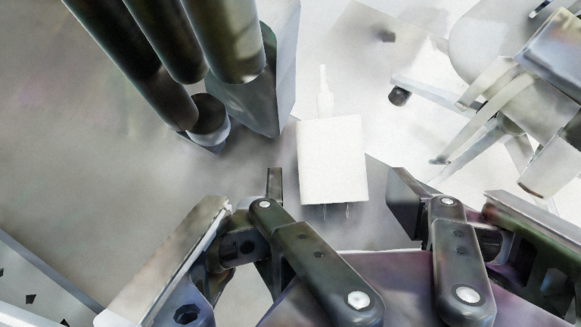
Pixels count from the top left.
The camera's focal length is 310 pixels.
The white charger located at (329, 162) or the spot at pixel (23, 116): which one is nearer the camera? Answer in a sentence.
Answer:
When the white charger located at (329, 162) and the spot at pixel (23, 116) are compared by distance to the camera, the closer is the white charger located at (329, 162).
The spot at pixel (181, 259) or the spot at pixel (48, 282): which one is nearer the camera? Answer in a sentence.
Answer:
When the spot at pixel (181, 259) and the spot at pixel (48, 282) are compared by distance to the camera, the closer is the spot at pixel (181, 259).
The spot at pixel (501, 251) or the spot at pixel (404, 283): which one is nearer the camera? Answer in a sentence.
Answer:
When the spot at pixel (501, 251) and the spot at pixel (404, 283) are compared by distance to the camera, the closer is the spot at pixel (404, 283).
The spot at pixel (286, 90) or the spot at pixel (259, 17): which one is nearer the camera? Answer in a sentence.
Answer:
When the spot at pixel (286, 90) and the spot at pixel (259, 17) are compared by distance to the camera, the closer is the spot at pixel (259, 17).
In three-dimensional space, how far apart are the spot at pixel (404, 283) and the white charger located at (329, 162)? Reply in plain English.
Answer:
Straight-line distance, the spot at pixel (404, 283) to the white charger located at (329, 162): 9.6cm.
How far is the spot at pixel (48, 282) from the spot at pixel (501, 251)? Answer in a sentence.
Answer:
The vector from the spot at pixel (48, 282) to the spot at pixel (501, 251) has a length of 21.9cm.
